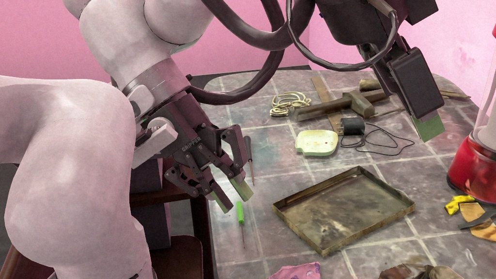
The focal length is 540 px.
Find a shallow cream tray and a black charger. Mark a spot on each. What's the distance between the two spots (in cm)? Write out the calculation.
Shallow cream tray: at (318, 143), depth ≈ 123.0 cm
Black charger: at (348, 129), depth ≈ 124.3 cm
Gap in the image plane ≈ 7.7 cm
Depth gap = 124.3 - 123.0 = 1.3 cm
Straight-line distance = √(gap in the image plane² + depth gap²) = √(7.7² + 1.3²) = 7.8 cm
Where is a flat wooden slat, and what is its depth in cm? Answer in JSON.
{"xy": [323, 91], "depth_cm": 144.7}
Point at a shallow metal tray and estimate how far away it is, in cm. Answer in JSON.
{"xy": [323, 219], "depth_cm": 101.0}
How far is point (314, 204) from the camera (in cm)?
104.9
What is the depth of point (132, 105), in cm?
73.0
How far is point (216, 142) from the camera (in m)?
0.764
